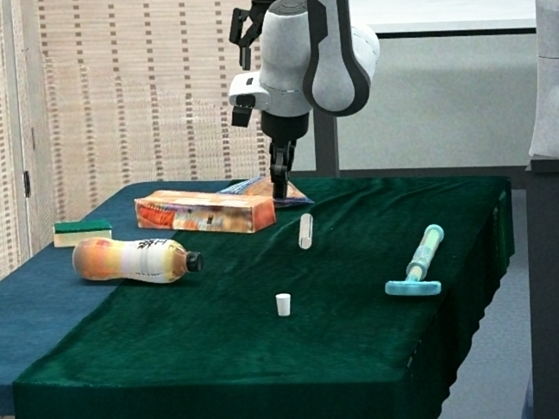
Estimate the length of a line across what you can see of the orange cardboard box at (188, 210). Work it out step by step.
True span ≈ 23.7 cm
Edges: (135, 208), (274, 215)
Span in pixels = √((274 - 135)² + (215 - 208)²) = 139 px
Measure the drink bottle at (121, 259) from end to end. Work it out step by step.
True span ≈ 18.2 cm
Edges: (72, 258), (186, 261)
Span in pixels = √((186 - 72)² + (261 - 258)²) = 114 px
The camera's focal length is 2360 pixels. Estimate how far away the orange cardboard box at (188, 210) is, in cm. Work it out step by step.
Depth = focal length · true span / span in pixels = 2360 · 23.7 / 139 = 402.4 cm
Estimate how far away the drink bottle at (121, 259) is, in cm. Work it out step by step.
Depth = focal length · true span / span in pixels = 2360 · 18.2 / 114 = 376.8 cm
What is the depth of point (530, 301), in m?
3.292
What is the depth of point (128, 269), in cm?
356.0
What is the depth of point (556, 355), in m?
3.298
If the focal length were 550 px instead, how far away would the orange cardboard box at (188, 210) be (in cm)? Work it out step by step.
Depth = focal length · true span / span in pixels = 550 · 23.7 / 139 = 93.8 cm
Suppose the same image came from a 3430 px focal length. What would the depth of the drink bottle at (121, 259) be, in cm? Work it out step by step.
Depth = focal length · true span / span in pixels = 3430 · 18.2 / 114 = 547.6 cm
